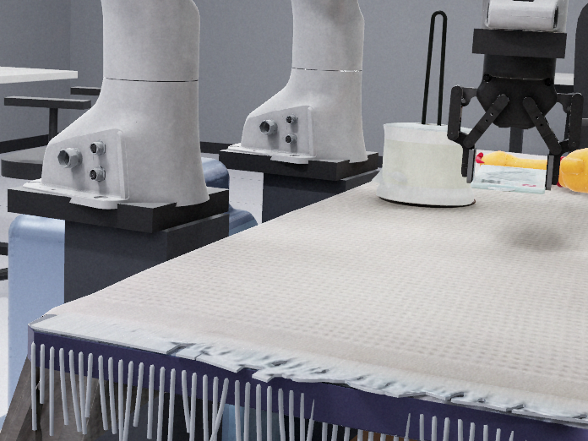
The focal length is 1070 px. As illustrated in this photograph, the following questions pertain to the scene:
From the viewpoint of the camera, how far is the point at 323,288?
37.34 inches

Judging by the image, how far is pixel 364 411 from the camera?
697 mm

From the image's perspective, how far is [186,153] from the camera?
121.4 centimetres

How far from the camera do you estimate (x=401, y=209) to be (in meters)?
1.368

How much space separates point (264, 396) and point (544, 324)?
263 mm

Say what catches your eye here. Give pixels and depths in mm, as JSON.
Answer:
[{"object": "black toilet paper stand", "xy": [443, 34], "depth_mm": 1393}, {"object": "orange rubber chicken", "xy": [580, 175], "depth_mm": 1558}, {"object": "flat package", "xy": [508, 176], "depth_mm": 1211}]

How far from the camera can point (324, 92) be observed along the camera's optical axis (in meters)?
1.631

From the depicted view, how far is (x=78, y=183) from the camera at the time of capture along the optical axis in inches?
48.45

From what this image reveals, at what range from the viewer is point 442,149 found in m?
1.376

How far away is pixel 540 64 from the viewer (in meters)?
1.111

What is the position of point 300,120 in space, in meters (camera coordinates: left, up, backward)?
(-0.010, 0.153, -1.639)

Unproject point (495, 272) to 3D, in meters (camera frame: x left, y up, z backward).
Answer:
(-0.193, -0.050, -1.041)

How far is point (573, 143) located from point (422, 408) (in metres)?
0.534

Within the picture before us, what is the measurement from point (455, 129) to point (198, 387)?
52.8 centimetres

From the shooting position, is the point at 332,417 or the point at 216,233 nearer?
the point at 332,417

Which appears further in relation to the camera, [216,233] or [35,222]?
[35,222]

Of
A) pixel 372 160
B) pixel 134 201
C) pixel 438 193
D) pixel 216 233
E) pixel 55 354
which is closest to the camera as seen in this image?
pixel 55 354

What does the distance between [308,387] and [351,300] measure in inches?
8.30
